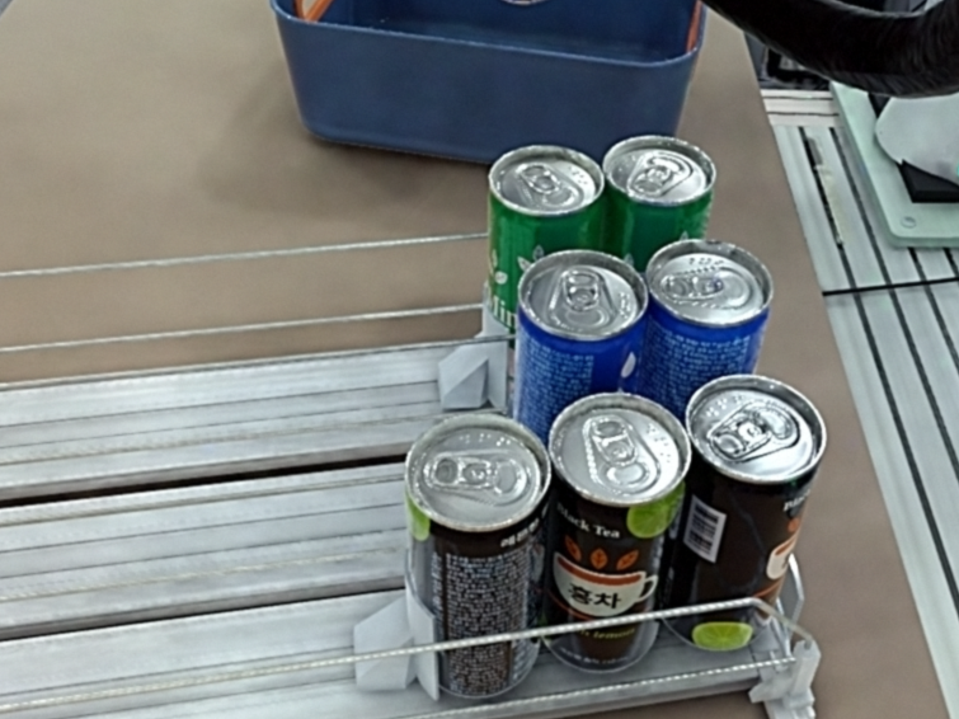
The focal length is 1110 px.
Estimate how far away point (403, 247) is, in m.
0.689
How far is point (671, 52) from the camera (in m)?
0.860
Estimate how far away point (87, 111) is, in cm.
79.3
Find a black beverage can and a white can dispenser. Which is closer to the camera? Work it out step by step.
Black beverage can: pixel (468, 564), depth ~ 38.8 cm
White can dispenser: pixel (141, 718), depth ~ 44.3 cm
Comparison: 38.8 < 44.3
Answer: black beverage can
